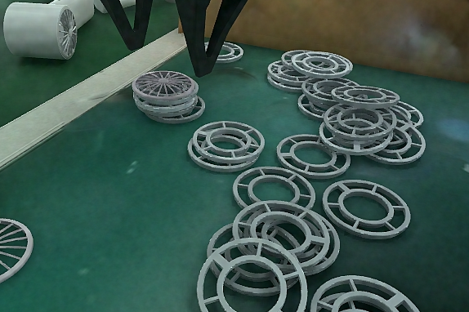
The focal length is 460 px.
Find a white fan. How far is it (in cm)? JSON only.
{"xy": [32, 33], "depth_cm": 44.1}
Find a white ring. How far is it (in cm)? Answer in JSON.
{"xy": [180, 121], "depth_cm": 36.4}
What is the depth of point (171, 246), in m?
0.25
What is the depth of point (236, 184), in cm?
29.5
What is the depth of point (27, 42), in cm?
44.6
